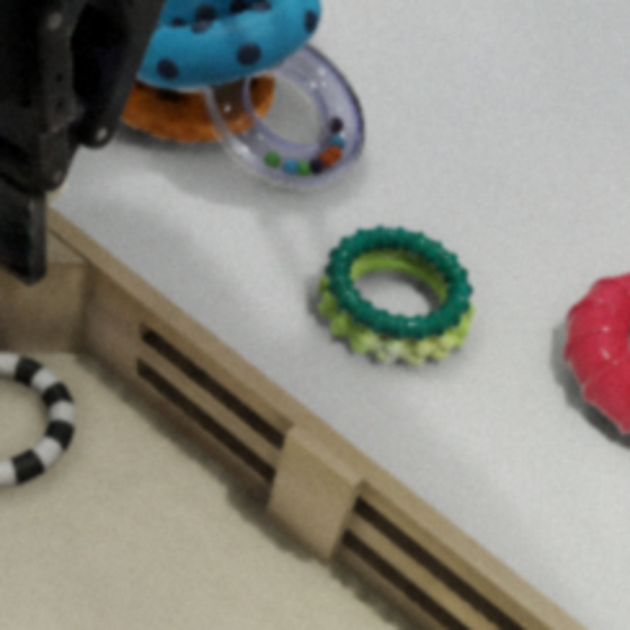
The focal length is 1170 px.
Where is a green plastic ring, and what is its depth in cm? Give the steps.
Pixel: (414, 241)
Edge pixels: (326, 266), (469, 301)
Apparent size = √((469 - 326)² + (301 - 266)²) = 147 px
Physical size ≈ 6.2 cm
Distance = focal length · physical size / apparent size = 1170 · 6.2 / 147 = 49.3 cm
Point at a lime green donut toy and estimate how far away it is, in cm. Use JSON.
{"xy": [424, 349], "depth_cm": 48.5}
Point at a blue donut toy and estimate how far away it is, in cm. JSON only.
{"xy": [259, 14], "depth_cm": 51.2}
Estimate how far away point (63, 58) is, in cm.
31.4
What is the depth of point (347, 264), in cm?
49.5
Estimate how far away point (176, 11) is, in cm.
55.9
